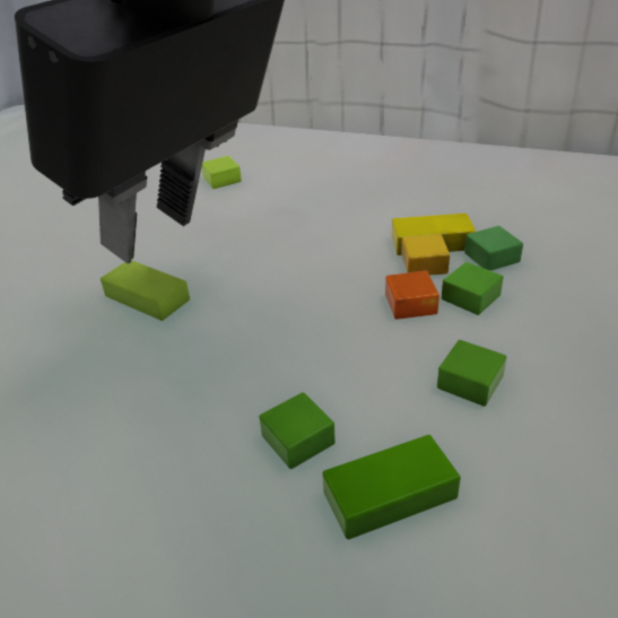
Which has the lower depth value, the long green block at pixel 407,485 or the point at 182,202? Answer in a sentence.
Looking at the long green block at pixel 407,485 and the point at 182,202, the camera sits closer to the long green block at pixel 407,485.
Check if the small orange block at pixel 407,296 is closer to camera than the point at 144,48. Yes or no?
no
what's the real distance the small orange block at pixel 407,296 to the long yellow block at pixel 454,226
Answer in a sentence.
The distance of the small orange block at pixel 407,296 from the long yellow block at pixel 454,226 is about 9.4 cm.
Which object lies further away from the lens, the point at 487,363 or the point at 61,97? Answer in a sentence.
Between the point at 61,97 and the point at 487,363, the one that lies farther from the camera is the point at 487,363.
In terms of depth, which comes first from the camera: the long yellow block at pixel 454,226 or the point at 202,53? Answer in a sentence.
When the long yellow block at pixel 454,226 and the point at 202,53 are compared by distance to the camera, the closer is the point at 202,53.
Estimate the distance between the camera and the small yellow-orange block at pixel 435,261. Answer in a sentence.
The small yellow-orange block at pixel 435,261 appears at a camera distance of 43.7 cm.
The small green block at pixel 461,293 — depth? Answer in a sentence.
The distance between the camera and the small green block at pixel 461,293 comes out to 40.6 cm.
